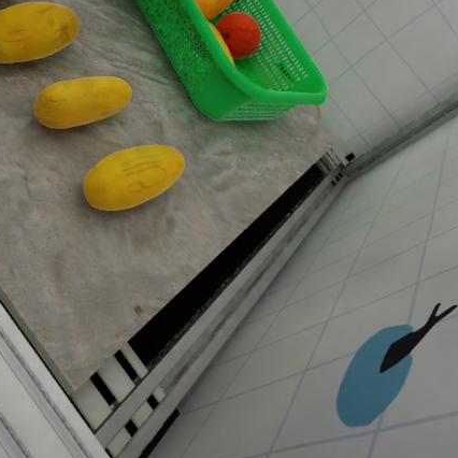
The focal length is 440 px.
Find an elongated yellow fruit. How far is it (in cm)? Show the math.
Position in the image: (37, 30)
Endpoints: (21, 3), (33, 59)
Span in the image = √((33 − 21)² + (59 − 3)²) = 57 px
Physical span ≈ 5.4 cm
Distance from the camera = focal length × physical span ÷ span in the image = 440 × 5.4 ÷ 57 = 41.7 cm
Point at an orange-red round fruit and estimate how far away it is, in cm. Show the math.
Position in the image: (234, 25)
Endpoints: (230, 13), (252, 53)
Span in the image = √((252 − 230)² + (53 − 13)²) = 46 px
Physical span ≈ 7.4 cm
Distance from the camera = focal length × physical span ÷ span in the image = 440 × 7.4 ÷ 46 = 70.8 cm
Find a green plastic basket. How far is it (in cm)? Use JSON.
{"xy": [230, 88], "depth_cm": 56.7}
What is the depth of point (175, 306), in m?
0.475
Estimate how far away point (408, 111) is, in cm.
84.7
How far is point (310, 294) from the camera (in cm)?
46.3
